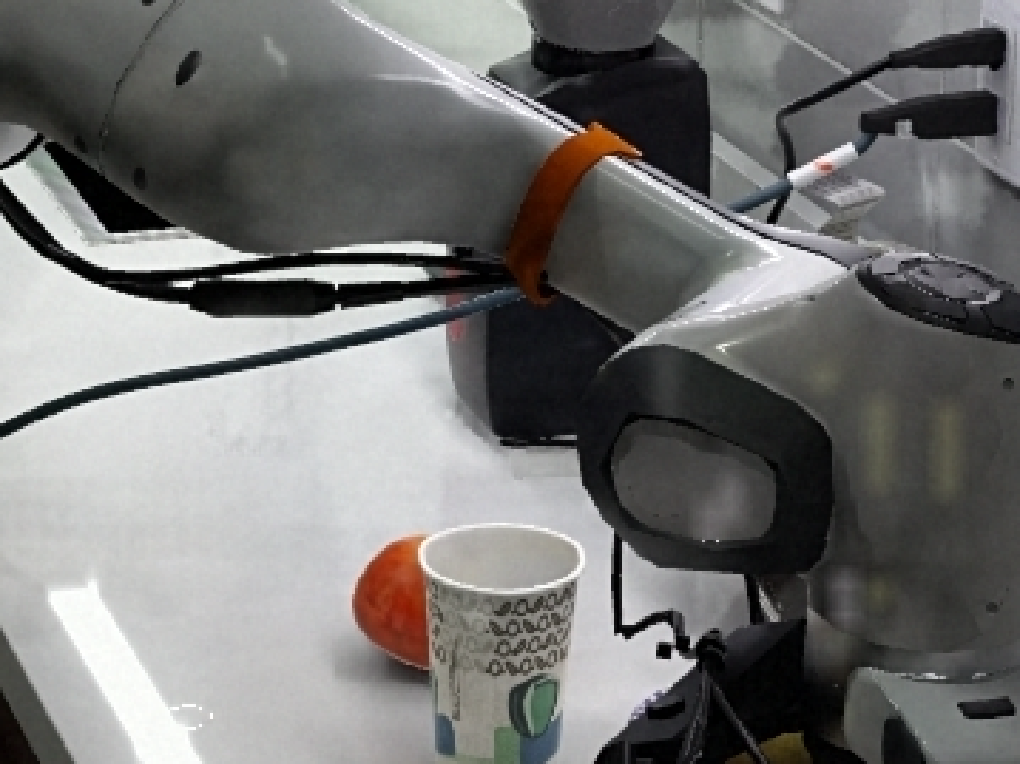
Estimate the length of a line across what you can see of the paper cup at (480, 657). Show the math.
True size ~ 6.9 cm
Edges: (429, 657), (568, 657)
Size in the image = 568 - 429 = 139 px
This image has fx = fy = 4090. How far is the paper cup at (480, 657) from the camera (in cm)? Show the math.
Depth = focal length * true size / size in the image = 4090 * 6.9 / 139 = 203.0 cm
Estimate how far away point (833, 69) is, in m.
2.602
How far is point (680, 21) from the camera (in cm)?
286.2
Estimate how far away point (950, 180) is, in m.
2.444
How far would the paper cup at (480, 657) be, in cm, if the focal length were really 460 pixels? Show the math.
Depth = focal length * true size / size in the image = 460 * 6.9 / 139 = 22.8 cm
